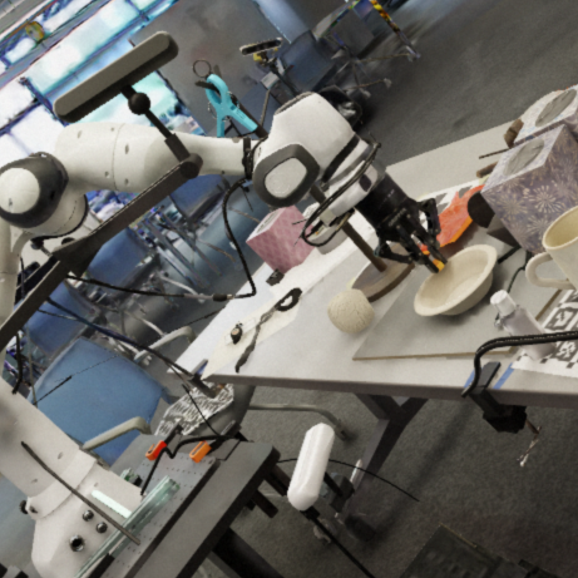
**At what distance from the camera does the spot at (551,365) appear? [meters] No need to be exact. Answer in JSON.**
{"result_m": 1.0}

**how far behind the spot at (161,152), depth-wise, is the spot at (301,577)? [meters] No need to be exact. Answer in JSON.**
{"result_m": 1.2}

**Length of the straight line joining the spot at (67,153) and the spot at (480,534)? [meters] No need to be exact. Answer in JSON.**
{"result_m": 1.4}

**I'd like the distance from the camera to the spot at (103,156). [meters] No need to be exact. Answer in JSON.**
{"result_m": 1.3}

